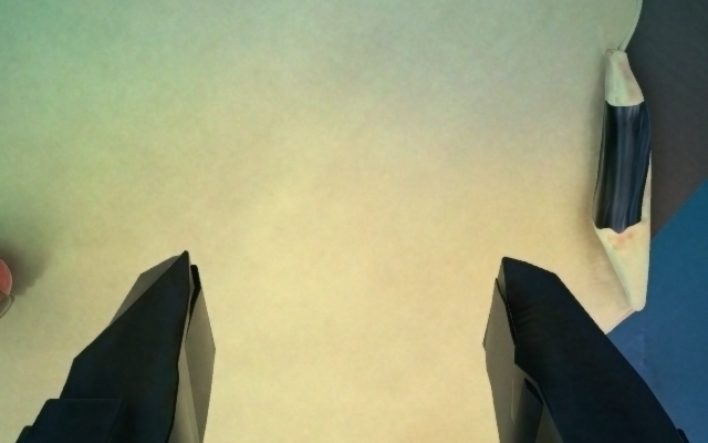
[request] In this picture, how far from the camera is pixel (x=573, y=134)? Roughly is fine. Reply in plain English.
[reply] It's 9 inches away.
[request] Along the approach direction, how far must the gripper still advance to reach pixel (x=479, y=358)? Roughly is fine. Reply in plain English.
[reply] About 4 inches, forward only.
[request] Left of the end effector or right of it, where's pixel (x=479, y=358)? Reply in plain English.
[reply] Pretty sure it's right.
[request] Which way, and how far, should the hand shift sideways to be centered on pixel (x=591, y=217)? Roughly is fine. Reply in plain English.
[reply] About 4 inches right.
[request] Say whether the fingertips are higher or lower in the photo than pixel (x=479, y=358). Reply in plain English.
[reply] In the photo, the fingertips appear higher than pixel (x=479, y=358).
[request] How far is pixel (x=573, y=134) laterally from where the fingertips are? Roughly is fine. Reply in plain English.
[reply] From here, 3 inches right.
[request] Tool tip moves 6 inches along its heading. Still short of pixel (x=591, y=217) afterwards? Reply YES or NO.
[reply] NO
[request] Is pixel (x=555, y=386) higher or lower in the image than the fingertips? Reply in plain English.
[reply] Pixel (x=555, y=386) is lower in the image.
